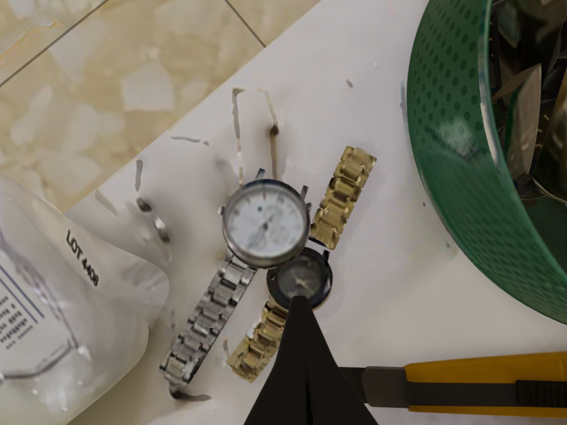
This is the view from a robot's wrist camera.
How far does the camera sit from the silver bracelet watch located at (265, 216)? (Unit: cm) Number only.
13.6

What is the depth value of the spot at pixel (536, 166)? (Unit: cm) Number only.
12.0

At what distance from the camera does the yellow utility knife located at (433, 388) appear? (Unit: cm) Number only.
14.2

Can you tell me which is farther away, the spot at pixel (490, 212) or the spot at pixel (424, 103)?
spot at pixel (424, 103)

